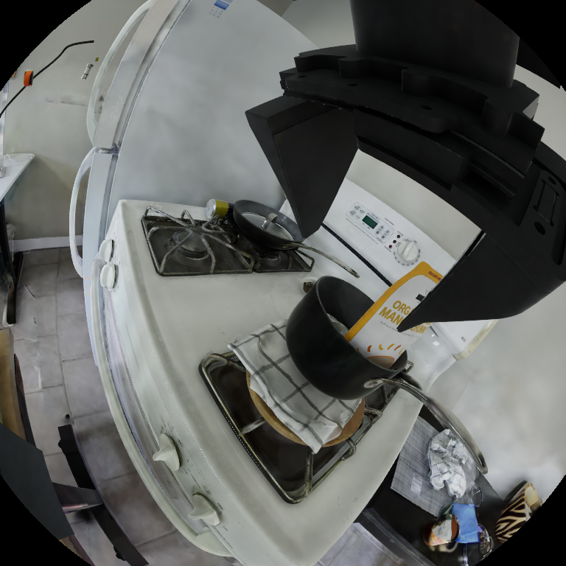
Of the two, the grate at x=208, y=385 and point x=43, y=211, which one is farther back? point x=43, y=211
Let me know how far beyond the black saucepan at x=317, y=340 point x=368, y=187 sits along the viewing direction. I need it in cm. 56.4
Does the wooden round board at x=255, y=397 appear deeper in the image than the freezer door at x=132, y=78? No
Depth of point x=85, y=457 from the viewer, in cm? 53.3
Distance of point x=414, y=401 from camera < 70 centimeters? Yes
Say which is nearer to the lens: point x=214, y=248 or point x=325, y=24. point x=214, y=248
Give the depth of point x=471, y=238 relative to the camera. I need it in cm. 57.8
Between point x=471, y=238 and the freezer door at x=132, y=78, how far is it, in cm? 102.0
